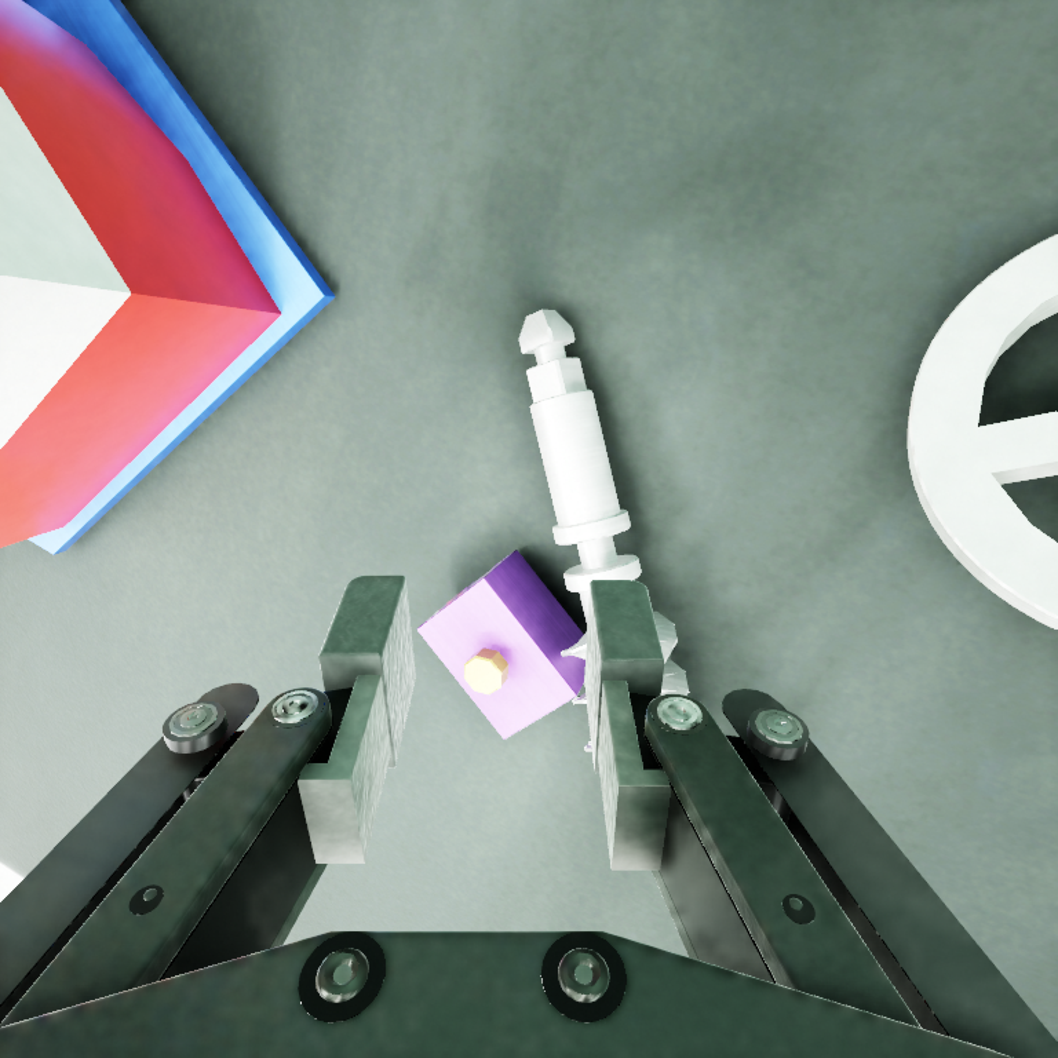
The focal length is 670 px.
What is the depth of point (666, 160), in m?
0.133
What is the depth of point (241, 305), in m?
0.151
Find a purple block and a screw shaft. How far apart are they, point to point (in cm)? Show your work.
Purple block: at (500, 663), depth: about 14.8 cm
Screw shaft: at (579, 485), depth: about 14.0 cm
Offset in the image plane: about 4.2 cm
Depth offset = 14.8 - 14.0 = 0.8 cm
Total distance = sqrt(offset in the image plane^2 + depth offset^2) = sqrt(4.2^2 + 0.8^2) = 4.3 cm
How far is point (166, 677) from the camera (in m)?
0.228
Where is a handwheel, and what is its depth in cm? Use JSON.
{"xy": [941, 477], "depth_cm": 10.8}
